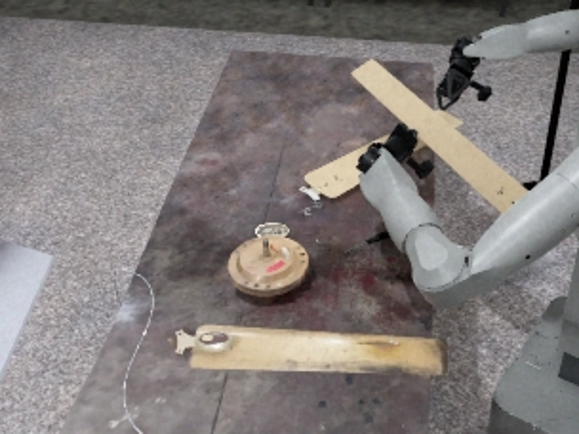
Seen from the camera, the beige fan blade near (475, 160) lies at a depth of 2.1 meters.
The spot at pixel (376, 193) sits 1.8 meters from the camera.
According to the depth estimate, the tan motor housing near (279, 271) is 1.9 meters from the camera.
